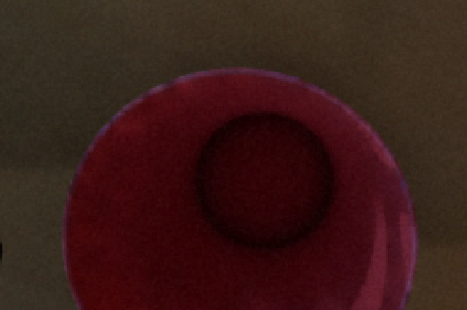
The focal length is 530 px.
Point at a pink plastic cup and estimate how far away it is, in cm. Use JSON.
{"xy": [196, 233], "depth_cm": 18.2}
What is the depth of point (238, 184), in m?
0.19
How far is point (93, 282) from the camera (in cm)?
12.1
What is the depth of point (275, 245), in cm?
19.7
